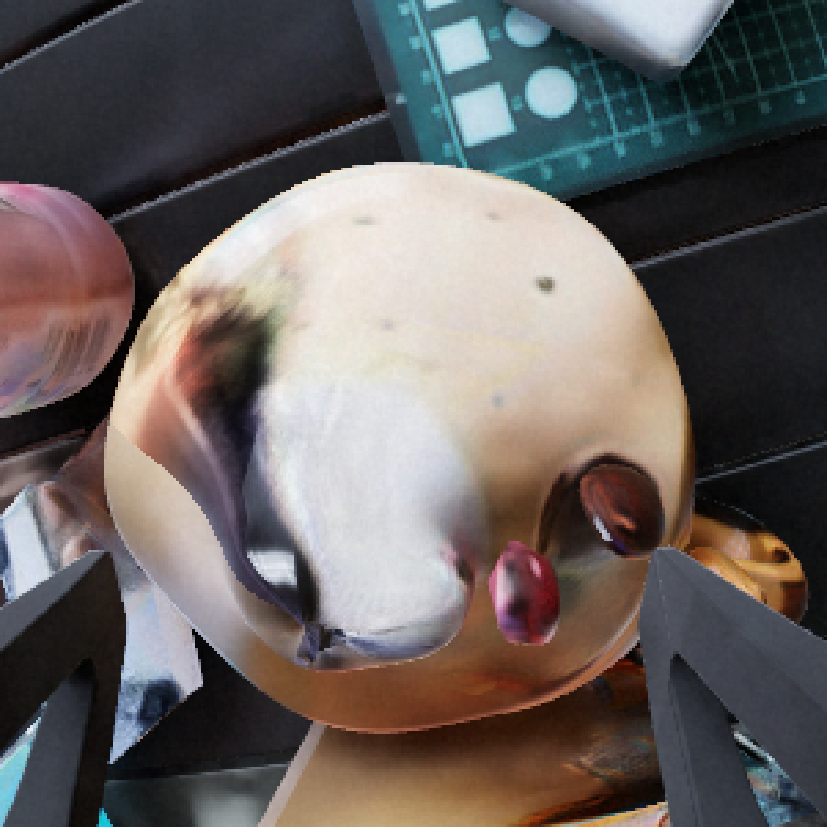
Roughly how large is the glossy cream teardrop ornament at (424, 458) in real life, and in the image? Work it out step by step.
Actual size ≈ 10.5 cm
Opposite edges: (210, 244), (612, 646)
Apparent size = √((612 − 210)² + (646 − 244)²) = 569 px
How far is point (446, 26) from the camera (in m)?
0.22
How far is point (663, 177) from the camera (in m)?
0.22
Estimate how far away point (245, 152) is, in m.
0.24
